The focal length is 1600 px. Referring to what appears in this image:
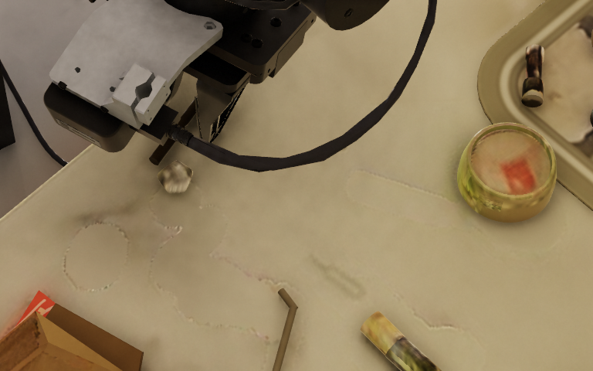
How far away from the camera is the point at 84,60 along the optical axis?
755 millimetres

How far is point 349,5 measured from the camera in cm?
70.1

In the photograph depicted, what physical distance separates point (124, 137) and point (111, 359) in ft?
0.368

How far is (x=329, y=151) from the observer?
29.18 inches

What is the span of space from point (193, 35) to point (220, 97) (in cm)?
4.3

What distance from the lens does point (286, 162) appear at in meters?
0.743

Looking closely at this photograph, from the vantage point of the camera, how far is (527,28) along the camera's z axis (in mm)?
917

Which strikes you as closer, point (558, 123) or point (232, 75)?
point (232, 75)

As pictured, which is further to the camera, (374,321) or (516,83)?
(516,83)

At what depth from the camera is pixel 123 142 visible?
2.506 feet

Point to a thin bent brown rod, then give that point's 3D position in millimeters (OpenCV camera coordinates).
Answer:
(282, 345), at (-7, 81, 806)

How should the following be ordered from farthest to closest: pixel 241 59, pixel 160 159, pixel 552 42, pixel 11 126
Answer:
1. pixel 11 126
2. pixel 552 42
3. pixel 160 159
4. pixel 241 59

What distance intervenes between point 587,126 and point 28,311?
0.322 meters

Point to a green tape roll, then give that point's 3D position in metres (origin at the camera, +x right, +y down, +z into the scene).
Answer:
[486, 174], at (0.101, -0.006, 0.846)

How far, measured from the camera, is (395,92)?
0.743 m

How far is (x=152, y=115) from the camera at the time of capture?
0.730 meters

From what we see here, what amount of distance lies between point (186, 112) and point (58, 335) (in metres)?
0.160

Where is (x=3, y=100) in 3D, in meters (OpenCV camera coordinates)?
(-0.241, -0.070, 1.314)

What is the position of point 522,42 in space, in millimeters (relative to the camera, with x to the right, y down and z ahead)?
(129, -82, 912)
